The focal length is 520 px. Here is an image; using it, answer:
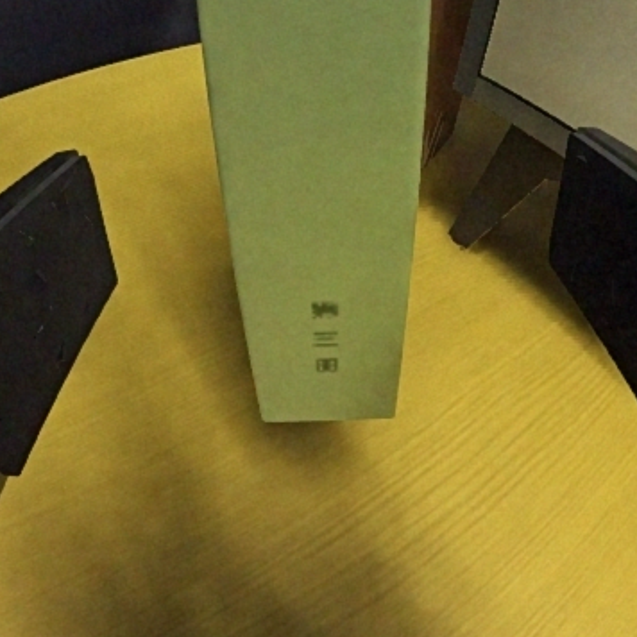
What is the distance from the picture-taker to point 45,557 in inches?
8.04

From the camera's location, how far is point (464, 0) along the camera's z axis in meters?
0.319

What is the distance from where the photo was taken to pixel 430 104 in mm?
361

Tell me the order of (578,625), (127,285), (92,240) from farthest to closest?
(127,285), (578,625), (92,240)

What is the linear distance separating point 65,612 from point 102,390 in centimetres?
12.2

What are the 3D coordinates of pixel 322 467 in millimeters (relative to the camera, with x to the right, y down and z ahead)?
(2, 75, 252)

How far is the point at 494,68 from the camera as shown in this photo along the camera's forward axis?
0.834 feet

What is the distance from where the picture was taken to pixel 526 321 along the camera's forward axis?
0.328 m

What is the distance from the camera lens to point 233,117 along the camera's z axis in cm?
9.1

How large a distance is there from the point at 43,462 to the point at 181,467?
74mm

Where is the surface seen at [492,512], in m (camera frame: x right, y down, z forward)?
(0.088, 0.099, 0.240)

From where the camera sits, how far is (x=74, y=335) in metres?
0.069

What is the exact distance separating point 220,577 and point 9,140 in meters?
0.447

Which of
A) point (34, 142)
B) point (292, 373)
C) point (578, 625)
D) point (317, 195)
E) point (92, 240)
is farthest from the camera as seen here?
point (34, 142)

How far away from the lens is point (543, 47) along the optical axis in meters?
0.223

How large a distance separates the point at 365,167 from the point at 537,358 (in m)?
0.253

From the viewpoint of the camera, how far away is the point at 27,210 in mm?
57

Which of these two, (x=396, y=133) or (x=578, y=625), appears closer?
(x=396, y=133)

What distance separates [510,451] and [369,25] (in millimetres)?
242

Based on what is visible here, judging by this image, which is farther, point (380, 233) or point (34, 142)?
point (34, 142)

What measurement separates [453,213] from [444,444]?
205 millimetres

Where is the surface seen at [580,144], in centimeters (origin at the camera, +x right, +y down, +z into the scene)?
(3.9, -2.6, 6.7)

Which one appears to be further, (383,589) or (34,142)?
(34,142)
